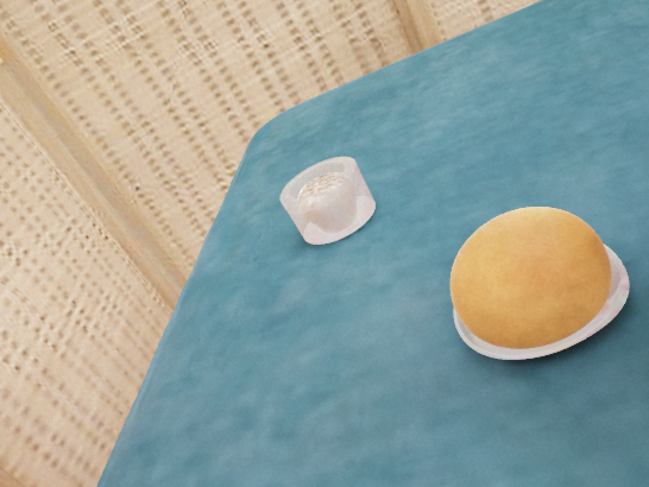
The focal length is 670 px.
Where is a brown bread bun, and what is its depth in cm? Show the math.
Pixel: (521, 298)
Opposite edges: (457, 314), (602, 241)
Size in the image = sqrt((602 - 457)^2 + (314 - 241)^2) = 162 px
Physical size: about 7.3 cm
Distance from the camera = focal length * physical size / size in the image = 670 * 7.3 / 162 = 30.2 cm
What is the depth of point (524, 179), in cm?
43.3
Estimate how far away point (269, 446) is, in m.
0.342
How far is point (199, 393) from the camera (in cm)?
40.3
